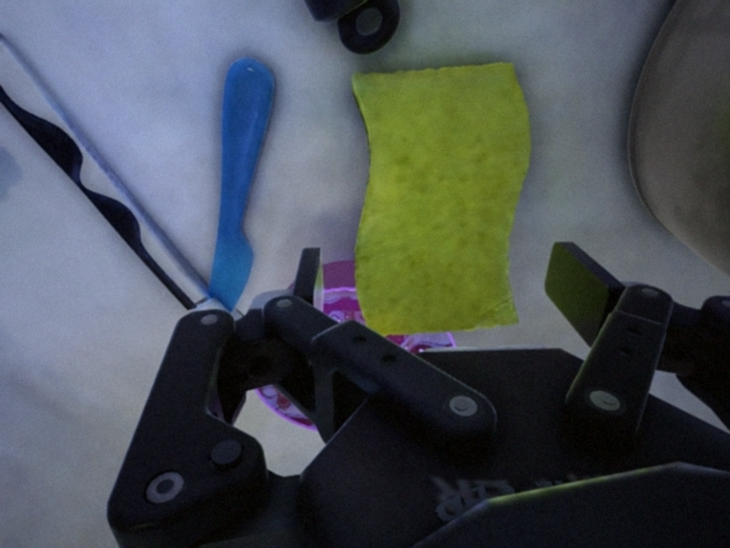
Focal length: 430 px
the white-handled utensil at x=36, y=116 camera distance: 20.6 centimetres.
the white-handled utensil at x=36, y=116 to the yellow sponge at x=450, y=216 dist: 20.1 centimetres.
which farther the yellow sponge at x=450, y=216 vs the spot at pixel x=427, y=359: The yellow sponge at x=450, y=216.
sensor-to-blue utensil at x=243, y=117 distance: 20.6 centimetres.
